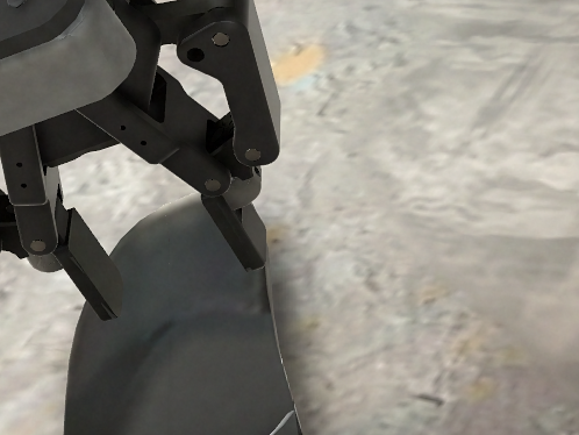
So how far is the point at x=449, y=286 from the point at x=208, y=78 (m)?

About 0.205 m apart.

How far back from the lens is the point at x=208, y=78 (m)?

About 1.008 m.

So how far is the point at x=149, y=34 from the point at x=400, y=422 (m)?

They're about 0.196 m apart.

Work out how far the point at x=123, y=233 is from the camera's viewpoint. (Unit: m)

It's about 0.947 m away.

